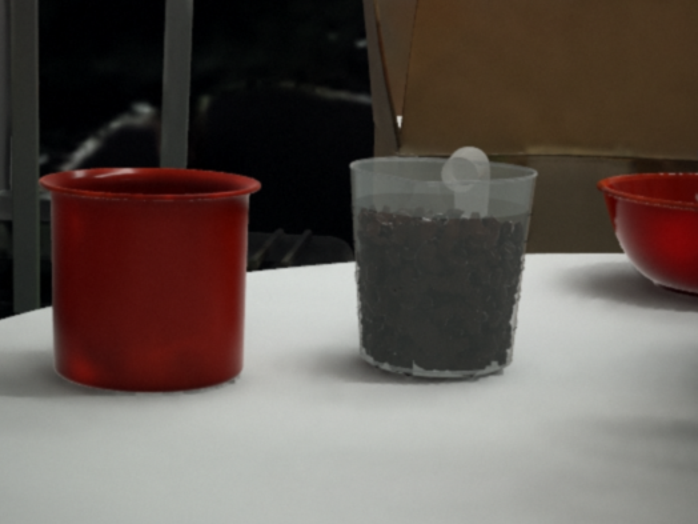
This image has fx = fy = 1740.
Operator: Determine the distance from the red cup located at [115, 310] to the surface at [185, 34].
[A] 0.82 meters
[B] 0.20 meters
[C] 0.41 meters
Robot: A
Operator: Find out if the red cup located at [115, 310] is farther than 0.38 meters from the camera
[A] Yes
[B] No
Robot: A
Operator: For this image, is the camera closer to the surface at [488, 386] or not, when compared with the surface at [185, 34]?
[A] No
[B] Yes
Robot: B
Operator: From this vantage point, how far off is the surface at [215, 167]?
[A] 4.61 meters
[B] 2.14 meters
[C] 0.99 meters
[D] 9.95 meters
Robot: B
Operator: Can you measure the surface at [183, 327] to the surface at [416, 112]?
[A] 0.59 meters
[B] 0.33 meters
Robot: A
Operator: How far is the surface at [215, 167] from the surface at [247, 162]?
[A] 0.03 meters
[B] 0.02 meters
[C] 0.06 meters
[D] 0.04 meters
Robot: D
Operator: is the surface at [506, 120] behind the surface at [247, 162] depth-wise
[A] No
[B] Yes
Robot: A
